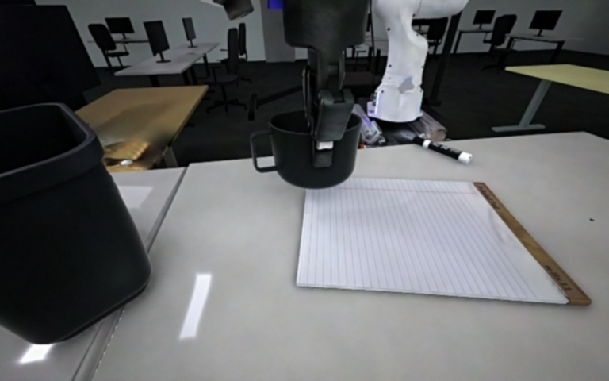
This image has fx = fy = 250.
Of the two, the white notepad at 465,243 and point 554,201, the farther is point 554,201.
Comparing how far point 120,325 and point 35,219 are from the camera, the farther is point 120,325.
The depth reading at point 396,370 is twenty-one centimetres.
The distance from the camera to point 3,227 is sixteen centimetres.
